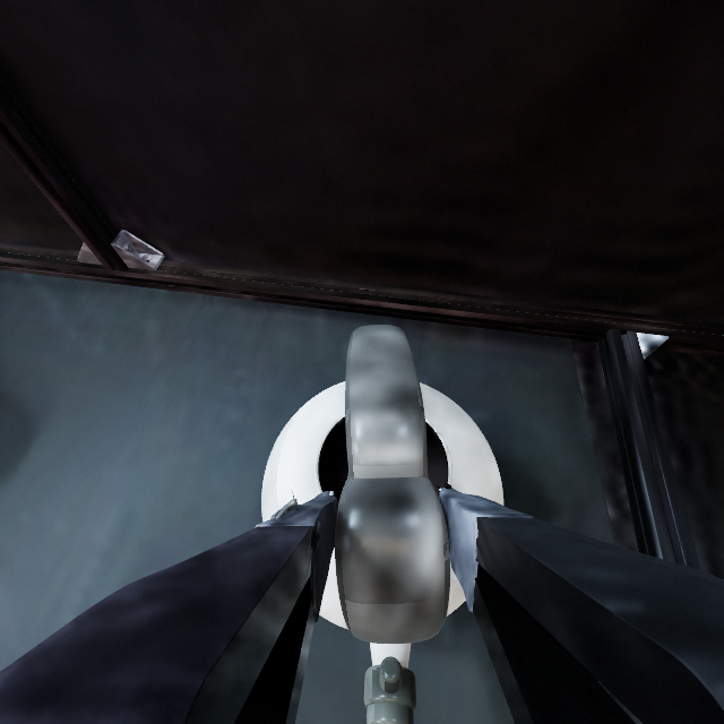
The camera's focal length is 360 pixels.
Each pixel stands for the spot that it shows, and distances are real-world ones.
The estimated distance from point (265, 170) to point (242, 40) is 7.0 centimeters.
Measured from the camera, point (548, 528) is 6.8 centimeters away.
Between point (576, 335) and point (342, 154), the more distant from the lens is point (576, 335).
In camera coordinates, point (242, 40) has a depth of 18.8 centimeters.
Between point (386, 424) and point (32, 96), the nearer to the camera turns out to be point (386, 424).
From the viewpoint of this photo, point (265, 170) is 24.7 centimeters away.
